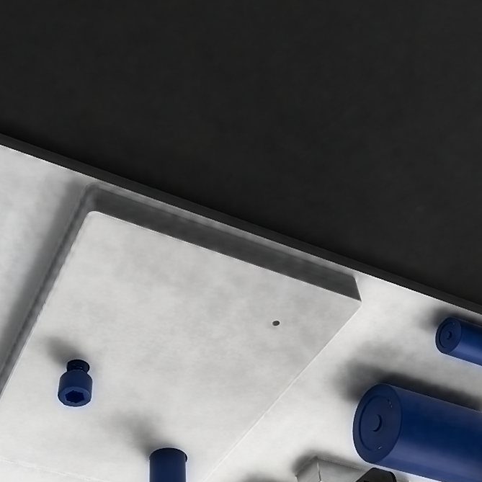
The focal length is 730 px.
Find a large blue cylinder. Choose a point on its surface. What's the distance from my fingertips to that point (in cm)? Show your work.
Where the fingertips would meet: pixel (181, 438), depth ≈ 8.0 cm
Large blue cylinder: pixel (382, 426), depth ≈ 30.1 cm
Forward = object depth - fingertip depth = 30.1 - 8.0 = 22.1 cm
Right of the fingertips ≈ 8.9 cm
Down from the fingertips ≈ 4.8 cm
Distance = sqrt(forward^2 + right^2 + down^2) = sqrt(22.1^2 + 8.9^2 + 4.8^2) = 24.3 cm
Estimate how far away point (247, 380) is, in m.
0.291
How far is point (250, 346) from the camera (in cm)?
27.7
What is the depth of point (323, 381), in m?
0.313
